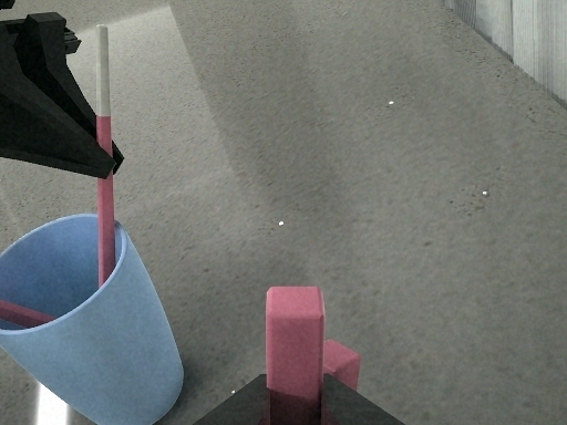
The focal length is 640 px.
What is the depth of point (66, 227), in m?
0.338
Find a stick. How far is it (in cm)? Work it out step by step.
Location: (102, 55)
Edges: (102, 24), (104, 149)
Apparent span = sqrt((104 - 102)^2 + (149 - 24)^2) = 125 px
Real span: about 5.6 cm
Depth = focal length * real span / apparent span = 640 * 5.6 / 125 = 28.7 cm
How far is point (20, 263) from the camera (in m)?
0.334
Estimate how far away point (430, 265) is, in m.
0.385
